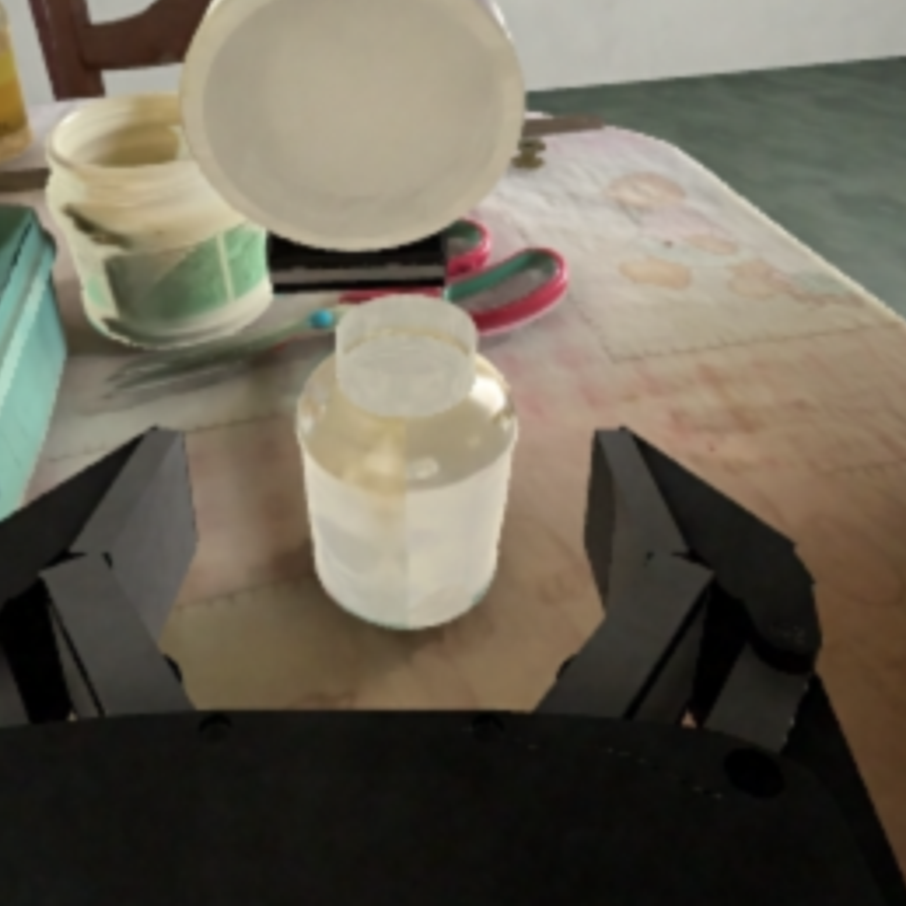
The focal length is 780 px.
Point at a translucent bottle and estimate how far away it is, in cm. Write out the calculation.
Location: (442, 487)
Edge pixels: (304, 461), (510, 461)
Size in pixels = 510 - 304 = 206 px
Actual size ≈ 5.4 cm
Depth = focal length × actual size / size in pixels = 780 × 5.4 / 206 = 20.4 cm
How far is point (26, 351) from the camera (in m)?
0.281
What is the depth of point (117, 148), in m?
0.361
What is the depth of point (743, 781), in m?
0.067
